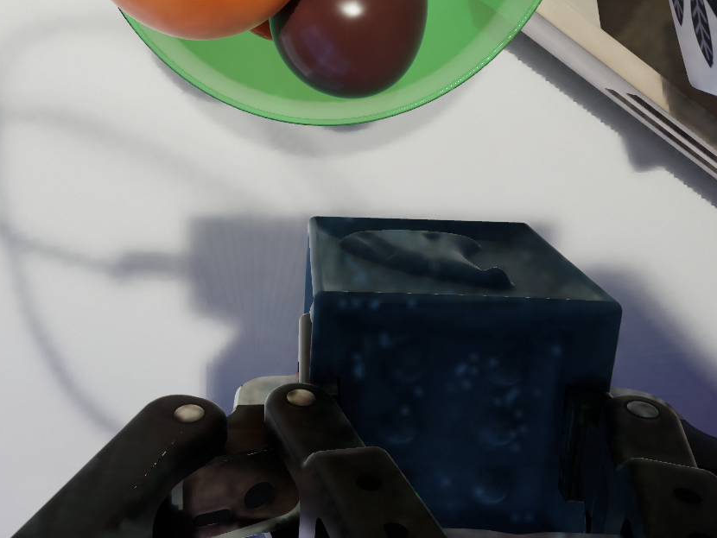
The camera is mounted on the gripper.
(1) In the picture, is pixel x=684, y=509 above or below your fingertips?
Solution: below
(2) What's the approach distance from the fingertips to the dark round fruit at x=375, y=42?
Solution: about 7.2 centimetres
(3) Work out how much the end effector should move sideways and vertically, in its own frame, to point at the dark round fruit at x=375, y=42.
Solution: 0.5 centimetres left, 6.9 centimetres up
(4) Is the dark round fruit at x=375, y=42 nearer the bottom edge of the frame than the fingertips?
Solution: no
